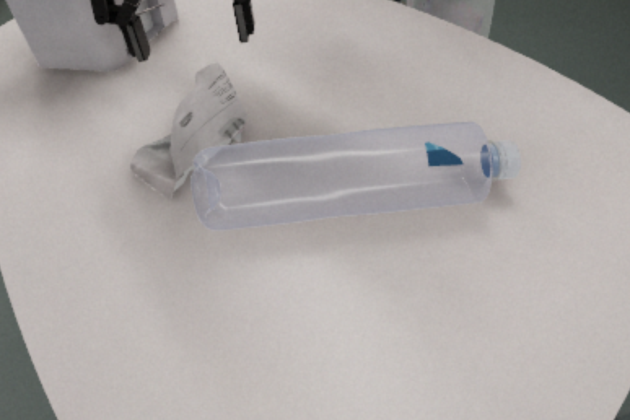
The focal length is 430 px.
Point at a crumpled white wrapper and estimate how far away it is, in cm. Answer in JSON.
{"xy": [215, 95], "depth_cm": 40.8}
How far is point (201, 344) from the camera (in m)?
0.28
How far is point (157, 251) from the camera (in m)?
0.33
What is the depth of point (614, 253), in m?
0.29
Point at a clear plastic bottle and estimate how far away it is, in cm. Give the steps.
Location: (355, 173)
Edges: (351, 132), (360, 214)
Size in the image = √((360 - 351)² + (214 - 132)²) = 82 px
Real size ≈ 5.9 cm
Distance from the camera = focal length × real size / size in the image = 430 × 5.9 / 82 = 30.9 cm
